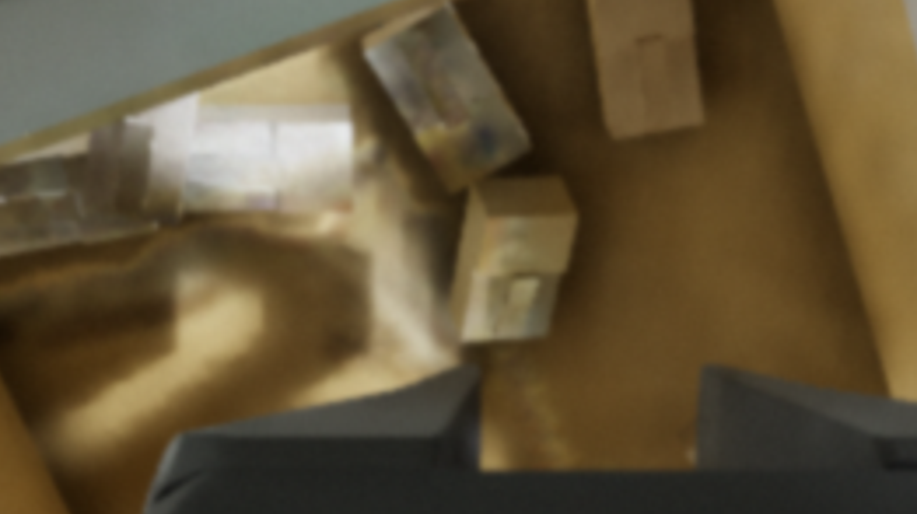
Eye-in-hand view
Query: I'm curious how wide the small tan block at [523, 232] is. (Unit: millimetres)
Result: 14 millimetres
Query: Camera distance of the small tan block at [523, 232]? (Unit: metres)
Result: 0.238 metres
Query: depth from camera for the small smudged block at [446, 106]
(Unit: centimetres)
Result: 23.6 centimetres
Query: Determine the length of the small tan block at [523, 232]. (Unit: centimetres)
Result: 2.1 centimetres
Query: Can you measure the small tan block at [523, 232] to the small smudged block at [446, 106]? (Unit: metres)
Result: 0.018 metres
